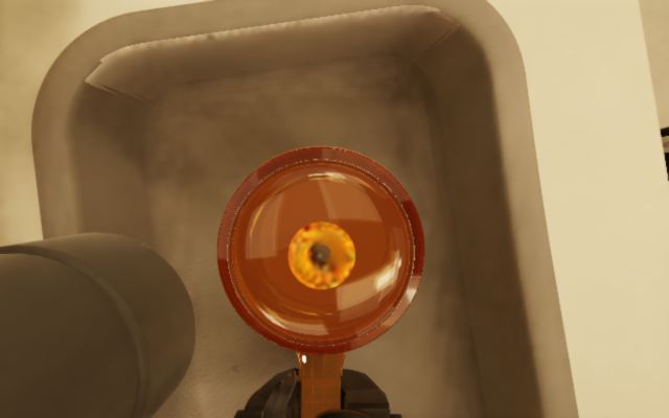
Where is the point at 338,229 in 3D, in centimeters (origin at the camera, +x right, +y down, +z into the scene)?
(0.1, 0.7, 15.4)

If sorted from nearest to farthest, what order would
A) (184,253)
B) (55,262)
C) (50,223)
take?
1. (55,262)
2. (50,223)
3. (184,253)

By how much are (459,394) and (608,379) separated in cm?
7.8

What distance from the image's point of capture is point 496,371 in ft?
0.618

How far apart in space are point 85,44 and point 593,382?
0.220m

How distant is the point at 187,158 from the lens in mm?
220

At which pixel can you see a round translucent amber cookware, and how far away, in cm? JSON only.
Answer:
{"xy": [305, 264], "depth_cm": 15.8}

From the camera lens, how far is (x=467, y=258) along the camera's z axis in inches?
7.87

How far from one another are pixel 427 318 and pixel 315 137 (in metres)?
0.109

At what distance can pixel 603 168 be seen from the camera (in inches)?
6.28

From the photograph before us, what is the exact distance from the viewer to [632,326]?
159mm

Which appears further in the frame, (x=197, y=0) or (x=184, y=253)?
(x=184, y=253)

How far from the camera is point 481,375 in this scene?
0.207 meters

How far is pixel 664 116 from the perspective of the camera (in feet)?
2.792

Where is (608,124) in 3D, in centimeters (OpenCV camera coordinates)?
(10.2, -3.1, 16.0)

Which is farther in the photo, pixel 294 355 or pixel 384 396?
pixel 294 355

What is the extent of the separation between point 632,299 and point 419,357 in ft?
0.329

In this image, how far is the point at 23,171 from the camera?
15.6 centimetres
